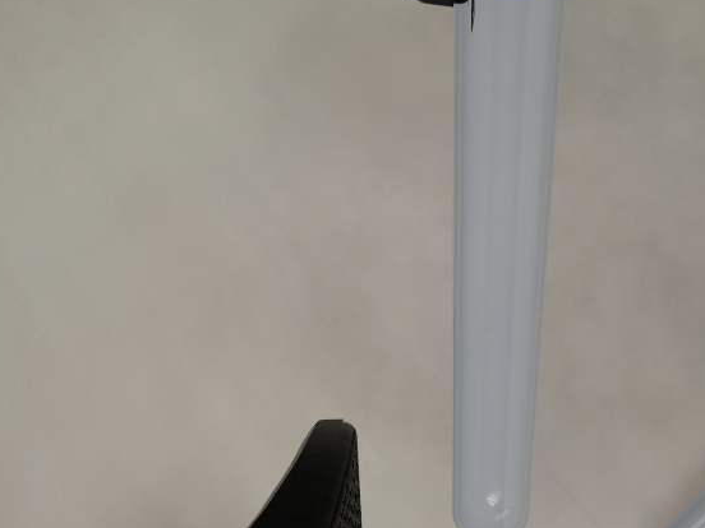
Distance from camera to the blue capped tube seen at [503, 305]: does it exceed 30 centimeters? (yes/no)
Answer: No.
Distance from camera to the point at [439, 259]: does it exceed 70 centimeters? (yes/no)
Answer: No.
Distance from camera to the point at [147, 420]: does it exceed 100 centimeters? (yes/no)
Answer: No.
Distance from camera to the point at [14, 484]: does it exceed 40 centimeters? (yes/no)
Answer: Yes.
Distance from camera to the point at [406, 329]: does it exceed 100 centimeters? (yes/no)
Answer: No.
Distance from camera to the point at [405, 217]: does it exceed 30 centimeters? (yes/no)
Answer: Yes.
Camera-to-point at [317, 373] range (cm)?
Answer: Measured from the camera, the point at [317, 373] is 47.7 centimeters away.
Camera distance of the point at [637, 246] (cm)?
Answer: Measured from the camera, the point at [637, 246] is 39.9 centimeters away.
